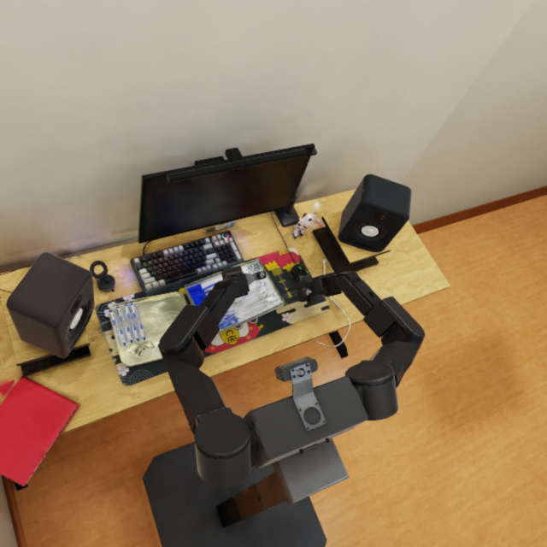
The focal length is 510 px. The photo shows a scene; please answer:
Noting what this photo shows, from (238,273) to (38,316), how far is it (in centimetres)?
58.8

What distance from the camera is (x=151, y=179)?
1.398 metres

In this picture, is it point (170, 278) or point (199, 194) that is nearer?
point (199, 194)

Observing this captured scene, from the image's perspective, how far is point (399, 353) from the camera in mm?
1426

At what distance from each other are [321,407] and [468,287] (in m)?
2.345

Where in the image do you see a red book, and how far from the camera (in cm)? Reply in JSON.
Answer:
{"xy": [26, 408], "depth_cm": 146.9}

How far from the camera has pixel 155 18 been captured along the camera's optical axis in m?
1.154

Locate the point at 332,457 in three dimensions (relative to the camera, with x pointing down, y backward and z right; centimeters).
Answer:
(44.5, -123.0, 14.3)

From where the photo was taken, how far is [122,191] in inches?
64.48

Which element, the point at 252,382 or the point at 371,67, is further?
the point at 252,382

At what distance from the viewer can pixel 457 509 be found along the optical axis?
2496 millimetres

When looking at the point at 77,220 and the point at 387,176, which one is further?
the point at 387,176

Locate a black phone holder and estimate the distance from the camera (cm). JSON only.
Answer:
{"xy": [104, 284], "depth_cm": 170.9}

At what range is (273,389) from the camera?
2.554 metres

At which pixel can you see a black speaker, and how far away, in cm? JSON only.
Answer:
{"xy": [58, 287], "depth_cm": 129.4}

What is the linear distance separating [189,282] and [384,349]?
2.452 feet

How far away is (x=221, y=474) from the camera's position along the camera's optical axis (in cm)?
106.9

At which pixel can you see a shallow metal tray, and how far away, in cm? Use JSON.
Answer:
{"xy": [153, 319], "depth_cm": 171.4}

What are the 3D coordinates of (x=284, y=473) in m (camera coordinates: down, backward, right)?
(0.463, -1.183, 0.025)

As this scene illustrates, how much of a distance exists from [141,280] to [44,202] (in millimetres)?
404

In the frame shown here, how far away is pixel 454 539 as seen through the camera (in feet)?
7.942
